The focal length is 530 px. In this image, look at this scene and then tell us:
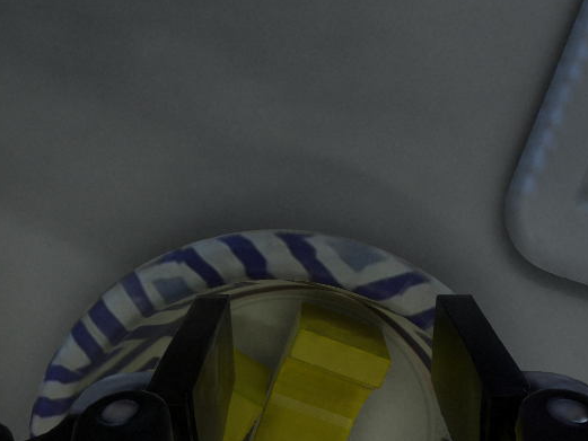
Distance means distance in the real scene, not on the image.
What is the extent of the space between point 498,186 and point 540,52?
0.141ft

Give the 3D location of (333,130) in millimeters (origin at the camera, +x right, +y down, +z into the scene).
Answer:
(13, -29, 173)

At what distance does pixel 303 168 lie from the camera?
17.5 centimetres

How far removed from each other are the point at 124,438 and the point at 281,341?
122 millimetres

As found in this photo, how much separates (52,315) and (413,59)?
15.0 centimetres

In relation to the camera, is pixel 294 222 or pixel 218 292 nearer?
pixel 218 292

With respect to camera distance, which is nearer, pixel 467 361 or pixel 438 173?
pixel 467 361

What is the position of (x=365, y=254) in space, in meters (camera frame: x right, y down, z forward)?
(0.019, 0.009, 0.140)

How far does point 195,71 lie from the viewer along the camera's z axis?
0.173 m

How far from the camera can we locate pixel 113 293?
14.5 cm

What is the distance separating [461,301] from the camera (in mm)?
105

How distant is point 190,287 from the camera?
0.460 feet

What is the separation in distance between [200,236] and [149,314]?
4.4cm

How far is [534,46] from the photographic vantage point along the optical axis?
0.166 meters

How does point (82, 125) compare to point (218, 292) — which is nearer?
point (218, 292)

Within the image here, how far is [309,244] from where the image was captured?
0.139 metres

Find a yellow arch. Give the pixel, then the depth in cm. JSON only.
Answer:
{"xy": [326, 364], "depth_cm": 15.0}

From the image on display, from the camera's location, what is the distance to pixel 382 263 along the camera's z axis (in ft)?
0.457
